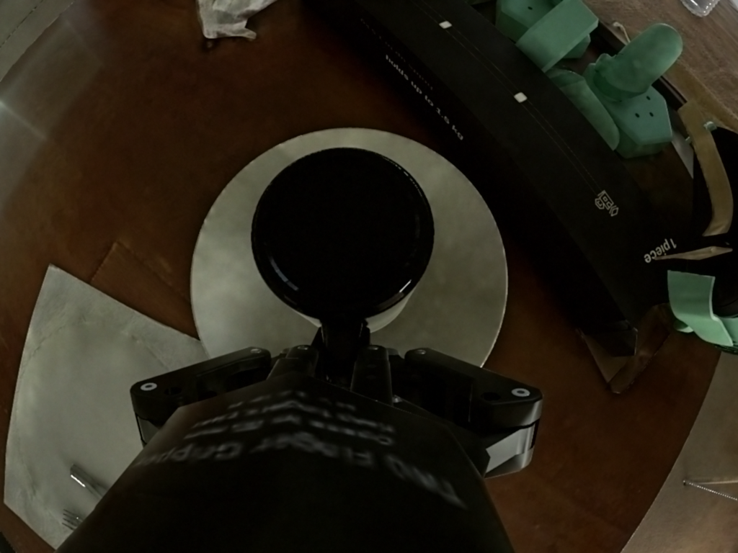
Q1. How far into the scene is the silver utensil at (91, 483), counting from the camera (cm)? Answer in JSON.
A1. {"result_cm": 23.5}

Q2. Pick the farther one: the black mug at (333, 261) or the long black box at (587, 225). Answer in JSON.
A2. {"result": "long black box"}

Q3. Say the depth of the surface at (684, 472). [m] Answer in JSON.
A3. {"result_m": 0.926}

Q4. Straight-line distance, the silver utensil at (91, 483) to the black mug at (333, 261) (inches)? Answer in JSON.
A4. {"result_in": 12.0}

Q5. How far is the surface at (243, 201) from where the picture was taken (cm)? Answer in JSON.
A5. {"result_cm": 26.7}

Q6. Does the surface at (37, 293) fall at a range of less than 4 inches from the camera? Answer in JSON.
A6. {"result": false}

